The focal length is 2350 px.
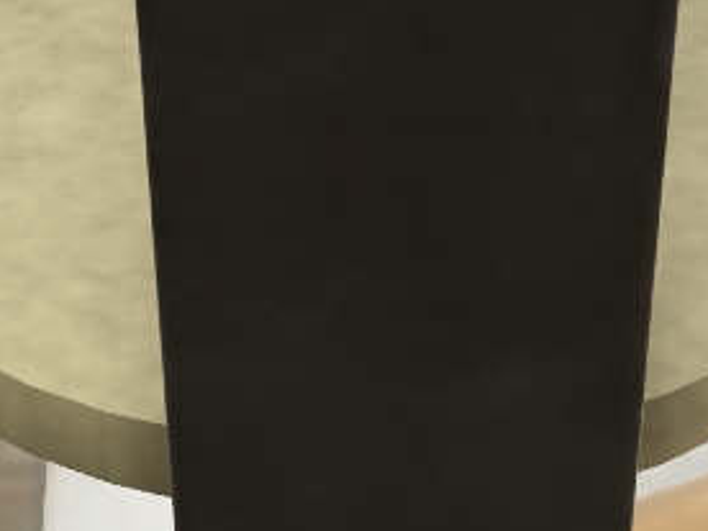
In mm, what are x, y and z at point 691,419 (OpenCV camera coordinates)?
(19, 8, 129)

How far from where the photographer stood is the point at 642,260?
10.7 centimetres

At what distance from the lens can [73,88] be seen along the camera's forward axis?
154 millimetres

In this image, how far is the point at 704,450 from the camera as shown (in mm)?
313

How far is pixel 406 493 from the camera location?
116 millimetres

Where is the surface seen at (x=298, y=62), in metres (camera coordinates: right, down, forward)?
(-0.002, -0.009, 0.100)

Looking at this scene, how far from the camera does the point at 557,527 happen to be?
11.7 cm

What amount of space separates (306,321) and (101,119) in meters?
0.05

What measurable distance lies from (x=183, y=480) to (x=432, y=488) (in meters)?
0.01

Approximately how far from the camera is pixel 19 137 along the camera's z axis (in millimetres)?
149

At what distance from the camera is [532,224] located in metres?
0.11

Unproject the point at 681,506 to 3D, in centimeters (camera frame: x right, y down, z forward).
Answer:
(3.9, 2.9, 28.0)

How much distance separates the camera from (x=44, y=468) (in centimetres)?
31.6

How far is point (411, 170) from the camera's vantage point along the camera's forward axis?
0.341 feet
